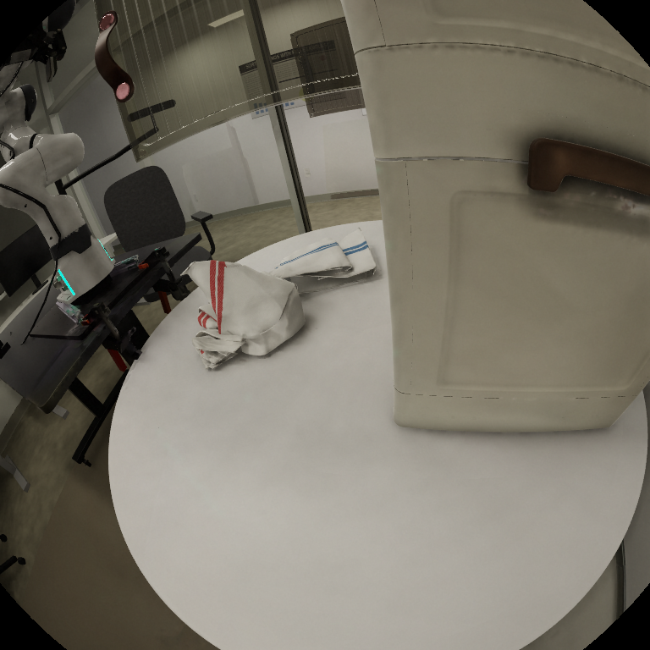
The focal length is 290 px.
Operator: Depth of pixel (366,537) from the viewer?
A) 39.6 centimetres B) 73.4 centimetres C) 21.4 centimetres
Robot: C
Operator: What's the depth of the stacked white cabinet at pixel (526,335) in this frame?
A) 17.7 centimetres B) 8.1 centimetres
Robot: A
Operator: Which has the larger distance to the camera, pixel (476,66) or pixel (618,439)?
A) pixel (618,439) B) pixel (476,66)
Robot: A
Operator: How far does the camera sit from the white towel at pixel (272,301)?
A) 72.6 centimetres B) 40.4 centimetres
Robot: B
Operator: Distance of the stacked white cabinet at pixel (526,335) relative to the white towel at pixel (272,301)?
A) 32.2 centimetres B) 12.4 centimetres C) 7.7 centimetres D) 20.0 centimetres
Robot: A
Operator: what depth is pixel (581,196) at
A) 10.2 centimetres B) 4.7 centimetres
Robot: A
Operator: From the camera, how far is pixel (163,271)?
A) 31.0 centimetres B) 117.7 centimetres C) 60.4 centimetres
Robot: C
